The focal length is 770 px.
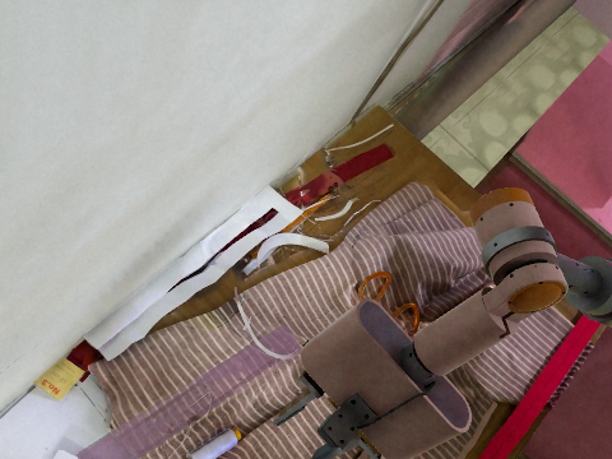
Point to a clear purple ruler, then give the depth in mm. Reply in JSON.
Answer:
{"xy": [137, 432], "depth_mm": 779}

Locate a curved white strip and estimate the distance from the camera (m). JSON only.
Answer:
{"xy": [278, 241], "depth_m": 0.937}

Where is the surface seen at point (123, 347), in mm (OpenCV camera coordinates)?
(-192, 124, 800)

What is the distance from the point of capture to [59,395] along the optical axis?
2.557 feet

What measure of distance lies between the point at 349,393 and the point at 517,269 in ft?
0.650

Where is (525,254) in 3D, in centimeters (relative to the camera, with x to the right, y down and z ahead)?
(17.3, 2.0, 61.1)

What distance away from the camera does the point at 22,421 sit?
2.489 feet

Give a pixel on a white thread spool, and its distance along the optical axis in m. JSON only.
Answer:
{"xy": [216, 446], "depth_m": 0.792}

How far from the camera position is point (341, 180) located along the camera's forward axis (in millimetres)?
1028

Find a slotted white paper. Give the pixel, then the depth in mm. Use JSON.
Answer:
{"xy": [133, 309], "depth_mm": 821}

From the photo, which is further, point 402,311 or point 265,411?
point 402,311

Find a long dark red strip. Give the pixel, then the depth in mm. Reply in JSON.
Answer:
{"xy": [383, 154], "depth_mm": 1072}

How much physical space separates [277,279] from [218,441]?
0.205 meters

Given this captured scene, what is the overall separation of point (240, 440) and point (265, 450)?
0.096 ft

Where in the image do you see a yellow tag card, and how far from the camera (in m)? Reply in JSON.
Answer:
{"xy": [61, 380], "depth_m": 0.787}

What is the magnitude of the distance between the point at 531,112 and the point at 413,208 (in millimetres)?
1443

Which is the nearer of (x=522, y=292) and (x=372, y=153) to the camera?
(x=522, y=292)

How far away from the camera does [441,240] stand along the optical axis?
97.9 centimetres

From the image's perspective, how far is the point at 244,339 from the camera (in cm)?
85.5

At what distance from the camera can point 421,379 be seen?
0.679m

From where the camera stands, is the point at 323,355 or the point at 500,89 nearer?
the point at 323,355

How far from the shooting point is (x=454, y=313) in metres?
0.649

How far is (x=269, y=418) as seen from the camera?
834 millimetres
